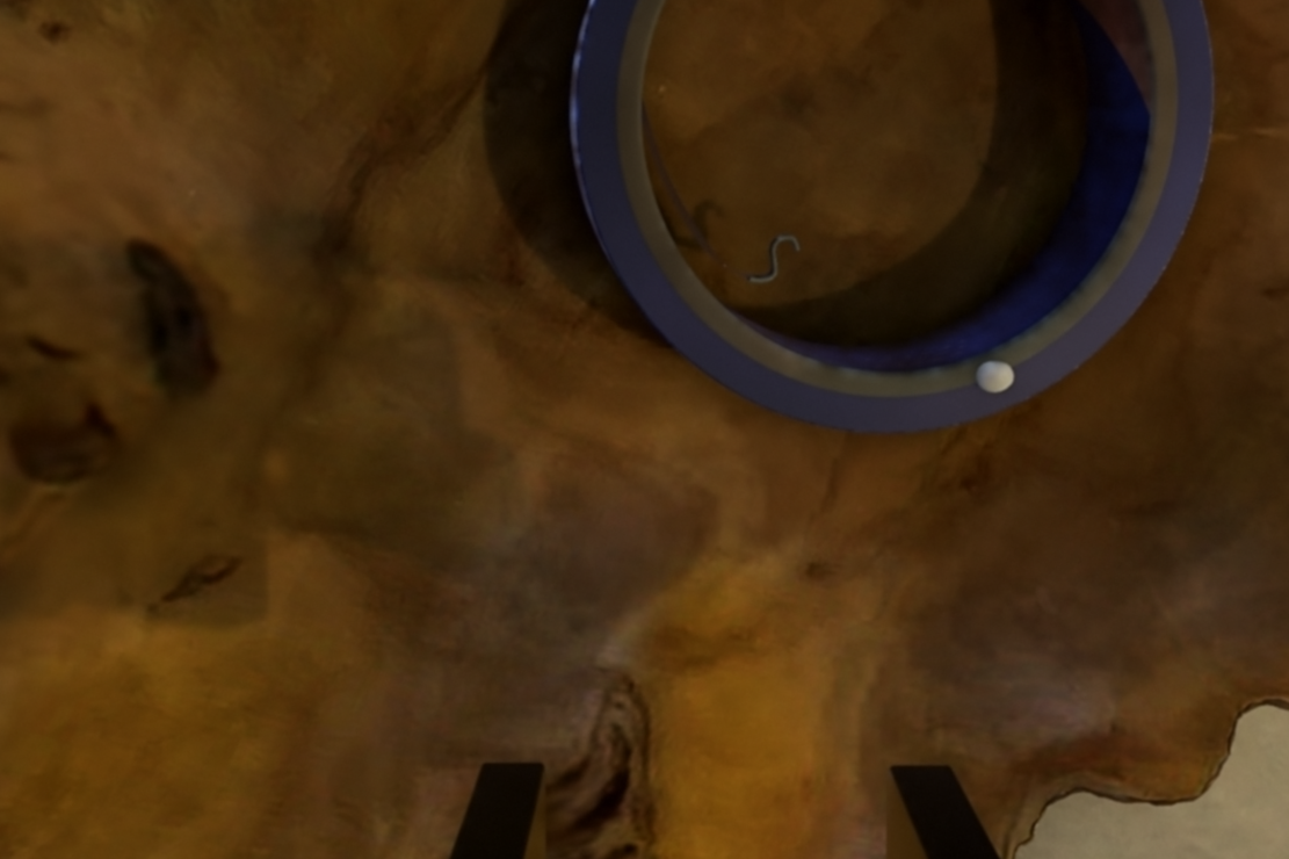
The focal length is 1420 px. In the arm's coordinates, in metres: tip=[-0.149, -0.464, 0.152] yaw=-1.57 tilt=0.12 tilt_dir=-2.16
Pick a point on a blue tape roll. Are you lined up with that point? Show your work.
Blue tape roll: at (1119, 200)
Spot straight below the gripper: (664, 663)
Error right in the image ~ 0.070 m
Error up in the image ~ 0.071 m
Image right, in the arm's axes = (cos(yaw), sin(yaw)) = (cos(-1.57), sin(-1.57)) = (0.001, -1.000)
Image up, in the arm's axes = (-sin(yaw), cos(yaw)) = (1.000, 0.001)
Move = error right * image right + error up * image up = 0.070 * (0.001, -1.000) + 0.071 * (1.000, 0.001) = (0.071, -0.070) m
New position = tip + move = (-0.149, -0.464) + (0.071, -0.070) = (-0.078, -0.534) m
Length of the move = sqrt(0.071**2 + (-0.070)**2) = 0.100 m
Lined up (within 0.02 m)? 0.100 >= 0.02, so no
